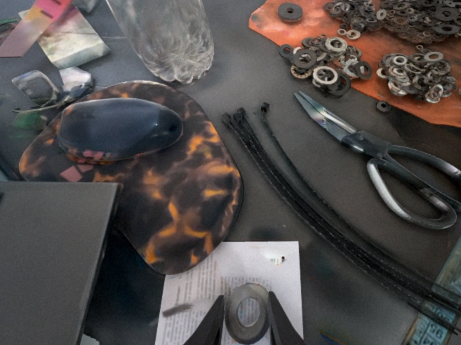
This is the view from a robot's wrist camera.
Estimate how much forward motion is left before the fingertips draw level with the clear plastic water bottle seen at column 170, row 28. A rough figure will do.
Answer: 5 centimeters in the pointing direction.
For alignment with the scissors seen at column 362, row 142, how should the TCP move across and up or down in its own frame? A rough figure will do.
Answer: Move 11 centimeters right and 10 centimeters up.
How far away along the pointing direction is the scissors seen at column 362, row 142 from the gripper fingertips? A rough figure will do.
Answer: I'd say 7 centimeters.
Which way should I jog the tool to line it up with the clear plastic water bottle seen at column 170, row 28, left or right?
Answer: Going by the photo, left.
